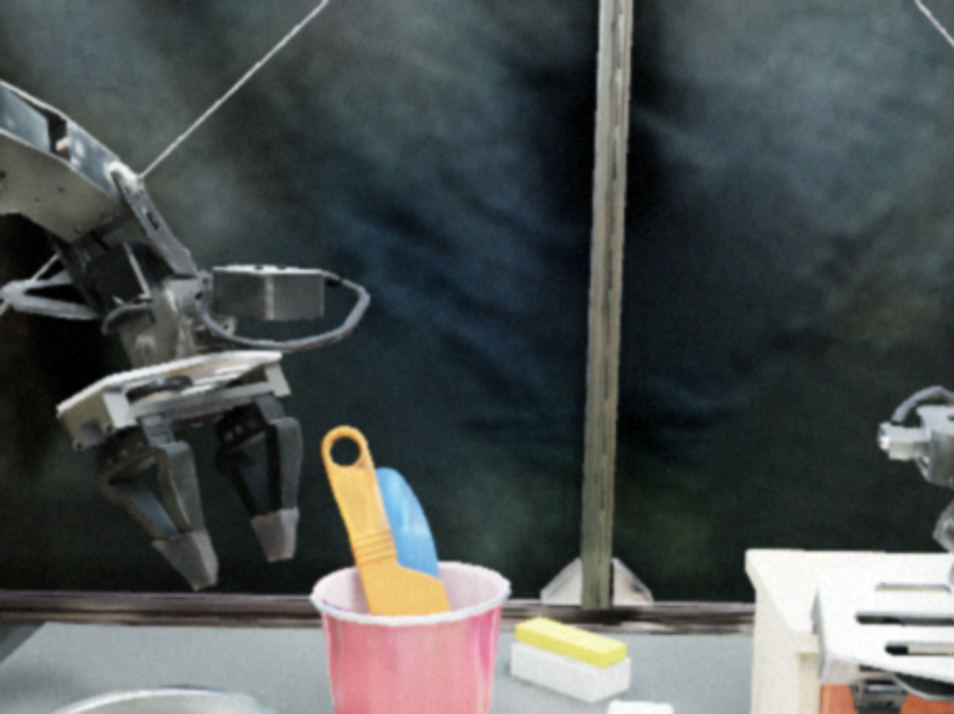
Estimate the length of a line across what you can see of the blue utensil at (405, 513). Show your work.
True span ≈ 5.6 cm
Endpoints: (395, 472), (420, 571)
Span in pixels = sqrt((420 - 395)^2 + (571 - 472)^2) = 102 px
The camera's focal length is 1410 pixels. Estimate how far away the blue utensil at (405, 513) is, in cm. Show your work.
Depth = focal length * true span / span in pixels = 1410 * 5.6 / 102 = 77.4 cm
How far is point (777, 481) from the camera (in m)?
1.02
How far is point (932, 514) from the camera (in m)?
1.03
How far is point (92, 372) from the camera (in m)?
0.99
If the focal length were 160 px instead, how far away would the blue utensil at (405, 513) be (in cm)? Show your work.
Depth = focal length * true span / span in pixels = 160 * 5.6 / 102 = 8.8 cm
